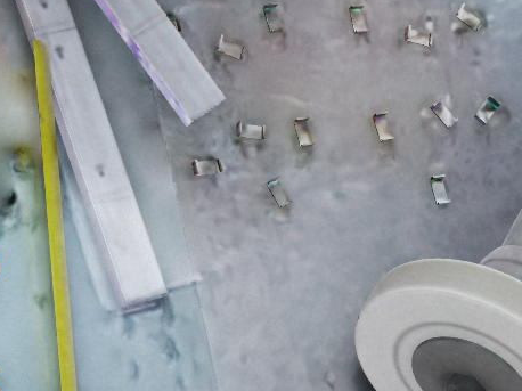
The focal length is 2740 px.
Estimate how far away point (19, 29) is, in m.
1.502
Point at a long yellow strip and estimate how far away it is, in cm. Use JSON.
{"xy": [43, 100], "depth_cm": 148.0}
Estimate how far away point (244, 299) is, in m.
1.496
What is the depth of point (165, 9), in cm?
153.9
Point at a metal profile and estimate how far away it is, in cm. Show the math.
Location: (168, 46)
Endpoints: (117, 31), (157, 2)
Apparent size = √((157 − 117)² + (31 − 2)²) = 49 px
Physical size ≈ 2.7 cm
Depth = focal length × physical size ÷ apparent size = 2740 × 2.7 ÷ 49 = 151.0 cm
